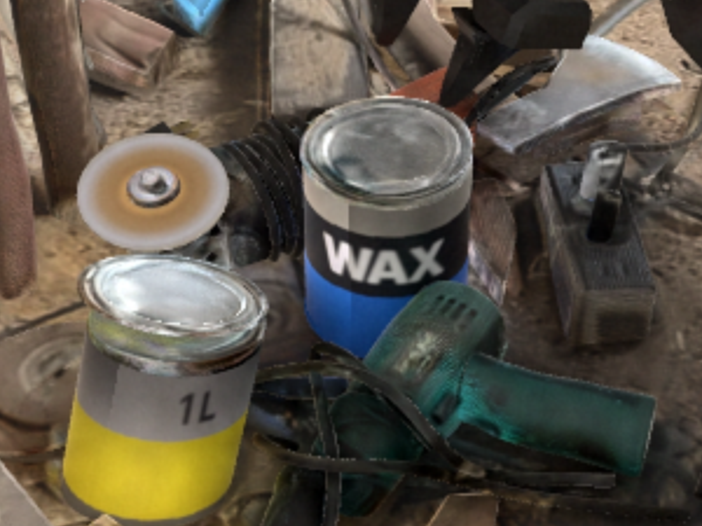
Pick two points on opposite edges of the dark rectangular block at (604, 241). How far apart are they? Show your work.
Actual span ≈ 5.5 cm
Edges: (550, 252), (640, 235)
Apparent span = √((640 − 550)² + (252 − 235)²) = 92 px
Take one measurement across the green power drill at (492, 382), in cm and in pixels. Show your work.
Actual span ≈ 15.6 cm
Edges: (388, 322), (640, 468)
Apparent span = √((640 − 388)² + (468 − 322)²) = 291 px
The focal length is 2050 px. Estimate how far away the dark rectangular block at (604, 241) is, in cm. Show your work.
Depth = focal length × actual span / apparent span = 2050 × 5.5 / 92 = 122.6 cm
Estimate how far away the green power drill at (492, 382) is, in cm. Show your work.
Depth = focal length × actual span / apparent span = 2050 × 15.6 / 291 = 109.9 cm
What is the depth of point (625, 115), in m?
1.314
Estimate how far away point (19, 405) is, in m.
1.120
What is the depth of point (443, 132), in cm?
114.4
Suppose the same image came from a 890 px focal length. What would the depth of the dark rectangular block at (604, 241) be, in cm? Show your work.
Depth = focal length × actual span / apparent span = 890 × 5.5 / 92 = 53.2 cm
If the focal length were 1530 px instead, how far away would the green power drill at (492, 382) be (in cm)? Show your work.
Depth = focal length × actual span / apparent span = 1530 × 15.6 / 291 = 82.0 cm
